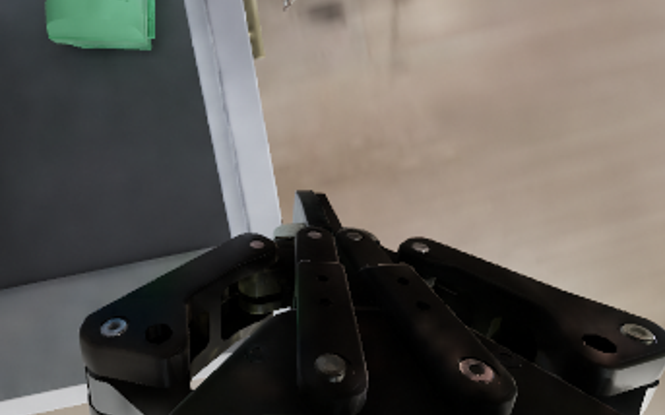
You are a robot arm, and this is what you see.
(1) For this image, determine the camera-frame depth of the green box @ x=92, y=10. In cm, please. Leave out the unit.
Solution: 26.8
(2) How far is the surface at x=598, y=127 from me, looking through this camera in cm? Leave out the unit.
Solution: 68.9
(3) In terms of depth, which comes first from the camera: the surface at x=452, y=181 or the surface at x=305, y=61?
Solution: surface at x=305, y=61
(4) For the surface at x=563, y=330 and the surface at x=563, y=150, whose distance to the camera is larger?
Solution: surface at x=563, y=150
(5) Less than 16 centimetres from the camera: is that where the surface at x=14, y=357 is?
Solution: no
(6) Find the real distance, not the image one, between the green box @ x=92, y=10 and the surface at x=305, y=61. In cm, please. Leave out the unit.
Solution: 31.3
